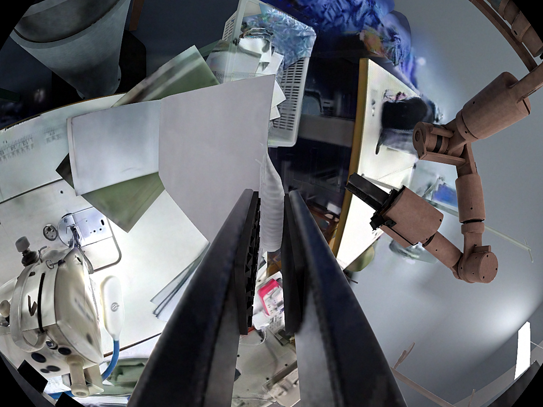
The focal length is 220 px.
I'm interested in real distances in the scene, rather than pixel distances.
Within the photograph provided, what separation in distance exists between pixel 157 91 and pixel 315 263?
353 mm

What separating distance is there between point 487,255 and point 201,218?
1.535ft

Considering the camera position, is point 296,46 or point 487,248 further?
point 296,46

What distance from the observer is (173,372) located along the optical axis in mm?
18

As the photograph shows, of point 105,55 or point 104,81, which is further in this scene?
point 104,81

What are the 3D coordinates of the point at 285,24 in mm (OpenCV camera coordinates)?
(47, -624, 567)

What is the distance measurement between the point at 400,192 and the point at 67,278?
0.498 m

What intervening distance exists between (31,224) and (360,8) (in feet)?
5.300

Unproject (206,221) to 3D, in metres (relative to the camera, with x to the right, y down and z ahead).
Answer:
(-0.052, 0.014, 0.168)

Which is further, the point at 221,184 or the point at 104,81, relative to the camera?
the point at 104,81

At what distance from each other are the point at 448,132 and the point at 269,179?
445 mm

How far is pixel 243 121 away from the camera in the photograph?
95 mm

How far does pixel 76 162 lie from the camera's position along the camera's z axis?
22.5 centimetres

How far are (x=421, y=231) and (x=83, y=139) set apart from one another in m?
0.581

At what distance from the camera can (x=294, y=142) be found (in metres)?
0.815

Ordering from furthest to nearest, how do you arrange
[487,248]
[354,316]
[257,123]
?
[487,248] → [257,123] → [354,316]

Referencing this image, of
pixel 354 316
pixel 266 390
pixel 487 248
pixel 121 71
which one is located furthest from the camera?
pixel 121 71

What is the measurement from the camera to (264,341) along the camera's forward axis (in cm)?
68.0

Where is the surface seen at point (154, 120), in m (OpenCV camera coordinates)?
(-0.185, -0.131, 0.289)

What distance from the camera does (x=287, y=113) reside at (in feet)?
2.634

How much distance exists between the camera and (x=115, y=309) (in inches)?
7.70

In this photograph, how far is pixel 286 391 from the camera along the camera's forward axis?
1.540 feet

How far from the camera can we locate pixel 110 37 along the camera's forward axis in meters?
0.181
